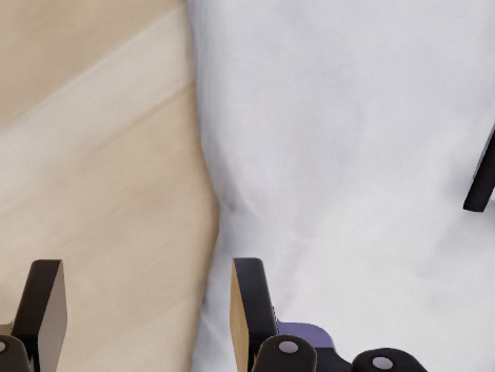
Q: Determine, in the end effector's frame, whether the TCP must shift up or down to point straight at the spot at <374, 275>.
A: Down.
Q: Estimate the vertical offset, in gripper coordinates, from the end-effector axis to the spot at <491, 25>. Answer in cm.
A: 5.1 cm up.
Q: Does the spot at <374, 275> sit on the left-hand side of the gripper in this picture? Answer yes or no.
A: No.
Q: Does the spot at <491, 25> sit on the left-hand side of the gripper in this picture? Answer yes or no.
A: No.
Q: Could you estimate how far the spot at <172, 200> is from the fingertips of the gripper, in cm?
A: Around 10.1 cm.
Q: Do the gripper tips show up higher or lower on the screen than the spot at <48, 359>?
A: Higher.
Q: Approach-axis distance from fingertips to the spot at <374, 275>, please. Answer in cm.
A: Around 9.0 cm.
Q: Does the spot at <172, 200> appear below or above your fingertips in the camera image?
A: Above.
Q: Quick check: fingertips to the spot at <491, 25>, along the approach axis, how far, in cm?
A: Around 9.0 cm.
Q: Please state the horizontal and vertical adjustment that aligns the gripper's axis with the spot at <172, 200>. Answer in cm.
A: 0.7 cm right and 2.1 cm down.
